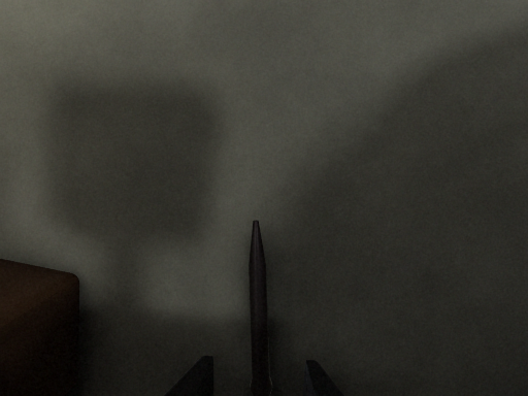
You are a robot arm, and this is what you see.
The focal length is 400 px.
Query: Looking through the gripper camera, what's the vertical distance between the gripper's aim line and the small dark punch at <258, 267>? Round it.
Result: 3 cm up
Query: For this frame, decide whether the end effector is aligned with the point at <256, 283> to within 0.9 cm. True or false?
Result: false
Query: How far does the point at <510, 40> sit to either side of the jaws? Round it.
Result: 6 cm right
